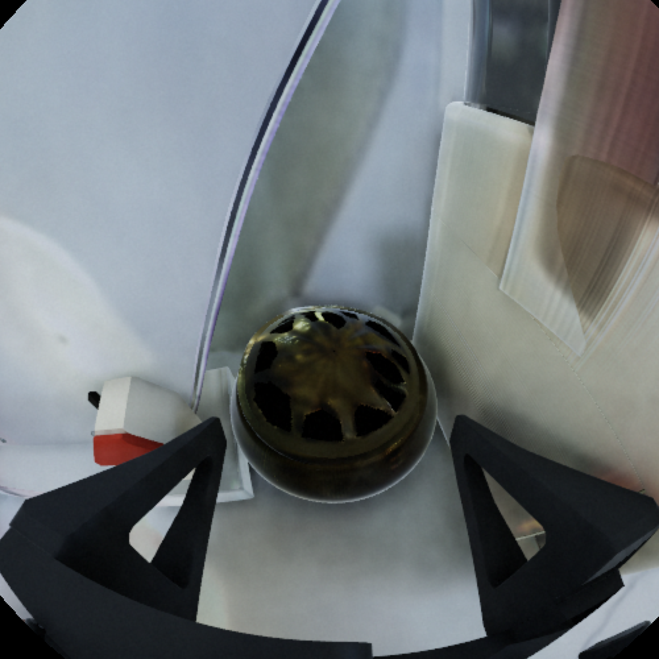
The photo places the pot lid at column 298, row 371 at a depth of 11.3cm.
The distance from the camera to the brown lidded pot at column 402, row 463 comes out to 10.9cm.
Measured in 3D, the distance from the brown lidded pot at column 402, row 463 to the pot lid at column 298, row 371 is 5.4cm.
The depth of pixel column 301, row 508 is 13.4cm.
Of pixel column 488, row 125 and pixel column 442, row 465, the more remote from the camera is pixel column 442, row 465.
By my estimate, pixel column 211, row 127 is 5.4cm from the camera.
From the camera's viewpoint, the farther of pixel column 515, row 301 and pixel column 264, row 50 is pixel column 515, row 301.
